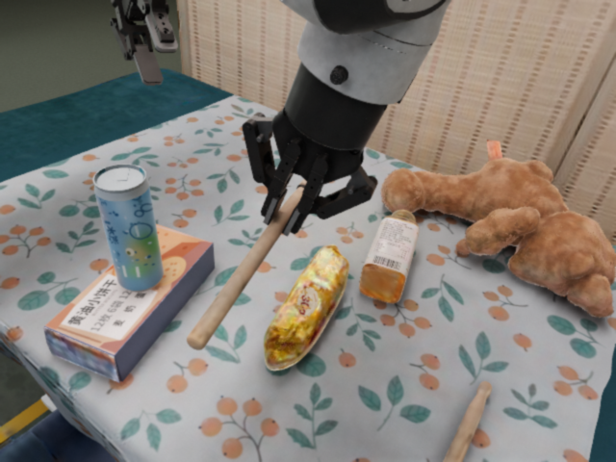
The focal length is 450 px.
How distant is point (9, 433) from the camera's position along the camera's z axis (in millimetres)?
1159

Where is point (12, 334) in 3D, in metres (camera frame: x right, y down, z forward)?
(-0.351, 0.123, 0.529)

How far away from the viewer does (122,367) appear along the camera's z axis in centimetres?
48.3

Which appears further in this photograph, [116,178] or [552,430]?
[552,430]

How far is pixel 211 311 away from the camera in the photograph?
36.0cm

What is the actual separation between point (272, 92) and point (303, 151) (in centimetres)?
86.1

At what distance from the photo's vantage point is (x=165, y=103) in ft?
3.453

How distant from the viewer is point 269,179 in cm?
41.7

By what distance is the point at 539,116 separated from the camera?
0.905 metres

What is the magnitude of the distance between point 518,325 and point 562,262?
0.104 metres

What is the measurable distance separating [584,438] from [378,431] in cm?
22.8

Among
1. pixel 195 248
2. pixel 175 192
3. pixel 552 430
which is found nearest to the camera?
pixel 552 430

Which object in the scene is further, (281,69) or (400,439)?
(281,69)

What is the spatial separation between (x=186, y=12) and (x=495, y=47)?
0.758 m

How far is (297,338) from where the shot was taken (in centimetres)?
51.2

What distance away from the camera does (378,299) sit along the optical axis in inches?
24.26

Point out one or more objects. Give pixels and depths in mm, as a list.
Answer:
- wooden stick [205,331]: 348 mm
- golden snack packet [312,306]: 546 mm
- drink bottle [377,275]: 593 mm
- blue can [134,253]: 488 mm
- brown plush toy [579,258]: 586 mm

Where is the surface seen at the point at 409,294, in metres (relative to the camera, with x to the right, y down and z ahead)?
(0.144, 0.090, 0.634)
